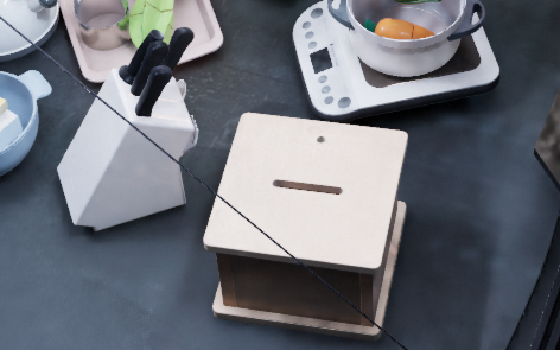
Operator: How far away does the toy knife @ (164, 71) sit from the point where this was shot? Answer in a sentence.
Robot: Looking through the camera, the toy knife @ (164, 71) is about 1.23 m away.
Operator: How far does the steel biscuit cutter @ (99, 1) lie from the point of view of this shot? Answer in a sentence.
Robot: The range from the camera to the steel biscuit cutter @ (99, 1) is 1.52 m.
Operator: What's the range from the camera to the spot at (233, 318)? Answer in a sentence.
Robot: From the viewpoint of this photo, the spot at (233, 318) is 1.28 m away.
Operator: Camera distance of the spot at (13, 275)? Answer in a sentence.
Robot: The spot at (13, 275) sits 1.33 m from the camera.
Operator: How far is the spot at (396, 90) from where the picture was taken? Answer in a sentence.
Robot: In this image, the depth of the spot at (396, 90) is roughly 1.40 m.
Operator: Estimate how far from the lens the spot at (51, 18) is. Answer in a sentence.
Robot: The depth at the spot at (51, 18) is 1.51 m.
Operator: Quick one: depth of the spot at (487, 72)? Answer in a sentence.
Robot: The distance between the lens and the spot at (487, 72) is 1.40 m.
